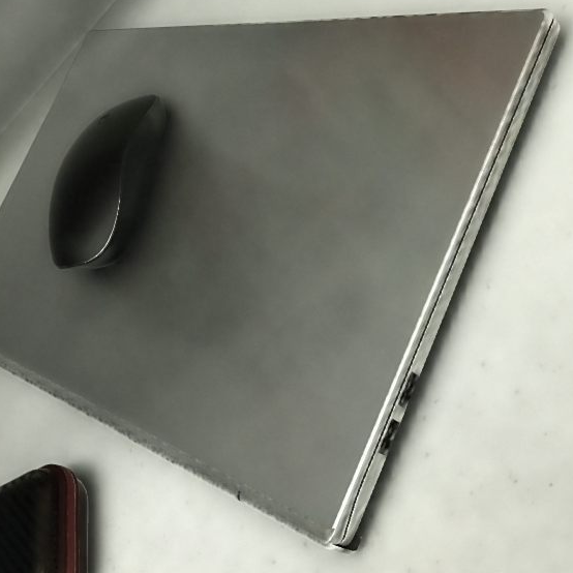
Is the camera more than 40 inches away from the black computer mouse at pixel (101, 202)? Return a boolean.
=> False
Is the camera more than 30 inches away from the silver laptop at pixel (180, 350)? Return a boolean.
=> False
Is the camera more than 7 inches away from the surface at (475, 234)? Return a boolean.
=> True
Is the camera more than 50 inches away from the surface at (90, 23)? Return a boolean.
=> False
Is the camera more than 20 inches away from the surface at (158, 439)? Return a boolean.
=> False
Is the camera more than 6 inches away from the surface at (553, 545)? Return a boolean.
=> True
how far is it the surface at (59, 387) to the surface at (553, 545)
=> 10.7 inches
